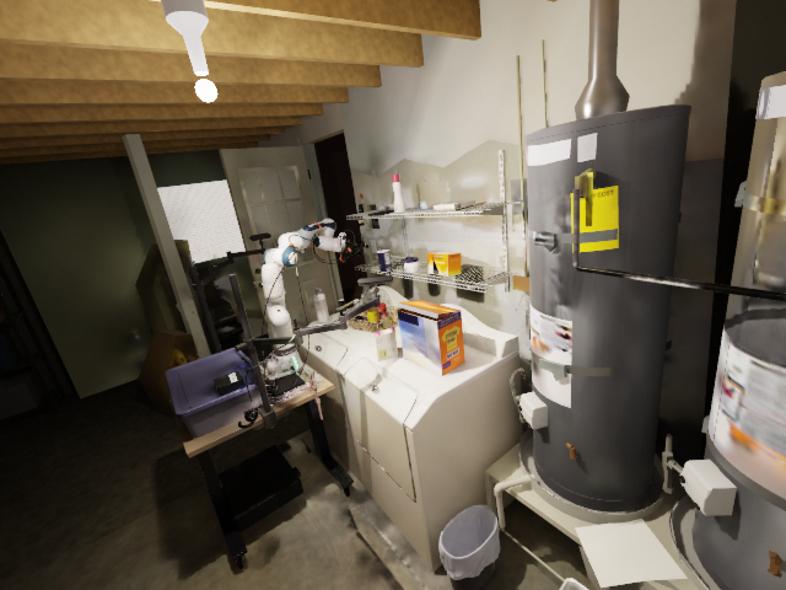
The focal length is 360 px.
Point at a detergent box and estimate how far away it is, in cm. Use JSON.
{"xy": [434, 336], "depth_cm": 159.9}
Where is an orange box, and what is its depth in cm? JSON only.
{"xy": [452, 263], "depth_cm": 200.1}
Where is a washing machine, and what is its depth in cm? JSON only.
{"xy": [383, 425], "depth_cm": 167.8}
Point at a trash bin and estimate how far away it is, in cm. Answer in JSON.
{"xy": [478, 536], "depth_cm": 173.9}
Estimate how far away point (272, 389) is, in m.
1.909
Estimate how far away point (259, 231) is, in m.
3.173
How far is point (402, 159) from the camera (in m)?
2.439
